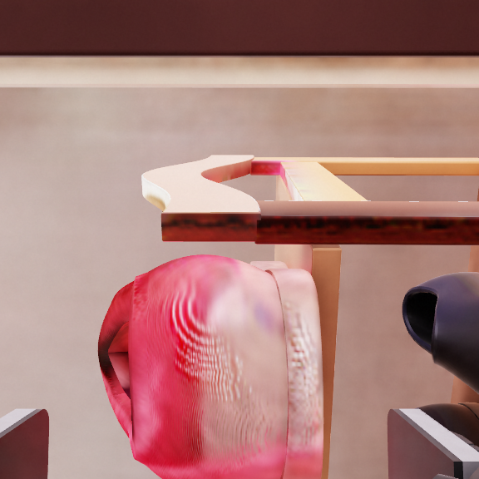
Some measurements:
Distance the end effector must still advance to draw level with the red slipper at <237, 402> in mm? -> 25 mm in the pointing direction.
how much further forward from fingertips to the surface at <104, 11>
Report lengths in mm. -> Close to 296 mm.
The surface at <398, 171> within 200 mm of the fingers' ends? Answer yes or no. -> No.
Quick one: lateral offset from the jaws to the red slipper in mm? -> Just about 5 mm to the right.
If the end effector should aim straight at the surface at <104, 11>, what in-plane move is needed in mm? -> Correction is 119 mm to the left and 288 mm up.
